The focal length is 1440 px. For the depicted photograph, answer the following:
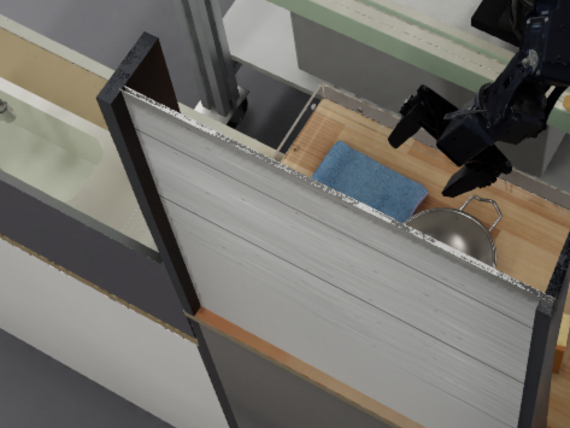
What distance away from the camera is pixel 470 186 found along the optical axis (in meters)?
1.181

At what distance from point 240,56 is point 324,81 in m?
0.116

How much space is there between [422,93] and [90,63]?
1.676 feet

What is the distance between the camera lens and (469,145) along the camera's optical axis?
1121 mm

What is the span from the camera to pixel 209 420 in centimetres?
166.6

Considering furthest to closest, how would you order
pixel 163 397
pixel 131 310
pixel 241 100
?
pixel 241 100 → pixel 163 397 → pixel 131 310

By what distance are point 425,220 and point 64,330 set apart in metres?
0.550

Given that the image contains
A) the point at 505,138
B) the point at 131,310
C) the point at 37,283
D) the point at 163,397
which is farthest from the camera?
the point at 163,397

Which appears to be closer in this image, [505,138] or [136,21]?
[505,138]

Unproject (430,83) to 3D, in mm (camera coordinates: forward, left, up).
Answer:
(1673, -170, 151)

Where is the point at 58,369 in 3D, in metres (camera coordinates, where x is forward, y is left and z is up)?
(1.861, 0.294, -0.202)

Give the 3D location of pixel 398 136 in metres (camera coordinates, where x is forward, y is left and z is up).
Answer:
(1.185, -0.093, 0.064)

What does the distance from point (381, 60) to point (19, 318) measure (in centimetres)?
54.4

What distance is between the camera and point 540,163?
66.71 inches

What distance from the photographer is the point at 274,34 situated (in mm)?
1853

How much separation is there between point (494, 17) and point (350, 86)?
379 millimetres

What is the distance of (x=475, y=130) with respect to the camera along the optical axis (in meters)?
1.111

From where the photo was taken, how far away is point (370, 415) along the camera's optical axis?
1.278m

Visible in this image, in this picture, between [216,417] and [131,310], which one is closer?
[131,310]

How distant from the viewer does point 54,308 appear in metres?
1.610

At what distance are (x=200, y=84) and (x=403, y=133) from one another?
736 millimetres

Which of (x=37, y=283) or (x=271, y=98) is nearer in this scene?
(x=37, y=283)

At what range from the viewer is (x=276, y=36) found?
6.073ft
